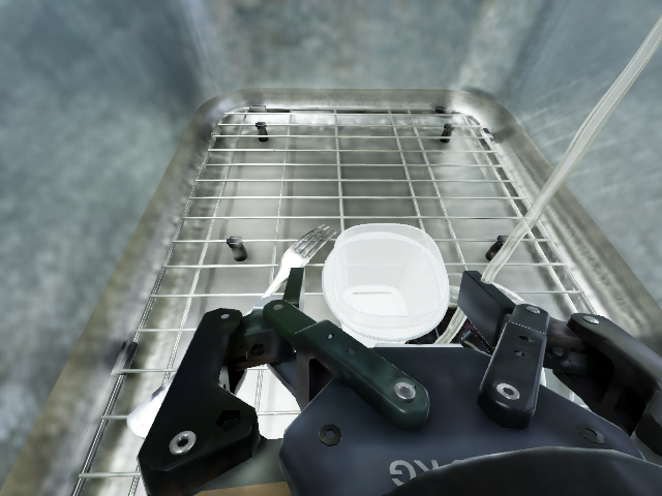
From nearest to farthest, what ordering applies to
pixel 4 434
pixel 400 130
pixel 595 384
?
pixel 595 384
pixel 4 434
pixel 400 130

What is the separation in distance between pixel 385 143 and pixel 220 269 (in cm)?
26.2

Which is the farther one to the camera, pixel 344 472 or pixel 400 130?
pixel 400 130

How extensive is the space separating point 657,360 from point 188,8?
0.447 m

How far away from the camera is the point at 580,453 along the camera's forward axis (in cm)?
4.0

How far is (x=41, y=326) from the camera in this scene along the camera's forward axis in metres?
0.164

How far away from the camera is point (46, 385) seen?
165 mm

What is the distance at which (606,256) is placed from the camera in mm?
243

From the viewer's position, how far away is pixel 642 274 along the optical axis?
0.714 ft

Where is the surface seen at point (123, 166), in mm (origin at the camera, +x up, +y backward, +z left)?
(63, -234, 162)

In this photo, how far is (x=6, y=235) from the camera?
0.150 metres

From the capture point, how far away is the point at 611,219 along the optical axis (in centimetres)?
24.1

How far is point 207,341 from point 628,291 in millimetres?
293

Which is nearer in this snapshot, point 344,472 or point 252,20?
point 344,472

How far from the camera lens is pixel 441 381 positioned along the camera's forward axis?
0.084 metres

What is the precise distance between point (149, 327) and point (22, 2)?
0.206m

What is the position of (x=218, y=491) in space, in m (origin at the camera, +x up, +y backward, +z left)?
(-0.051, -0.063, 0.023)
